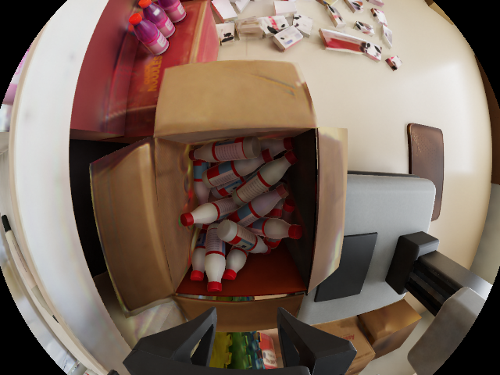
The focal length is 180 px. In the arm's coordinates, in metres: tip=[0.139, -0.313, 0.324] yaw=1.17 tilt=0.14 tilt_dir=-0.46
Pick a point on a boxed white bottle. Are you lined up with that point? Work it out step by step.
Boxed white bottle: at (232, 168)
Going straight down, the gripper lands at: (249, 219)
Error right in the picture ≈ -0.032 m
Error up in the picture ≈ 0.098 m
Picture right, in the arm's axes = (cos(yaw), sin(yaw)) = (cos(1.17), sin(1.17)) = (0.390, 0.921)
Picture up, in the arm's axes = (-sin(yaw), cos(yaw)) = (-0.921, 0.390)
Move = error right × picture right + error up × picture up = -0.032 × (0.390, 0.921) + 0.098 × (-0.921, 0.390) = (-0.103, 0.009) m
Goal = tip + move = (0.139, -0.313) + (-0.103, 0.009) = (0.036, -0.304) m
Distance to move = √((-0.103)² + 0.009²) = 0.103 m
Lined up (within 0.02 m)? 0.103 ≥ 0.02, so no
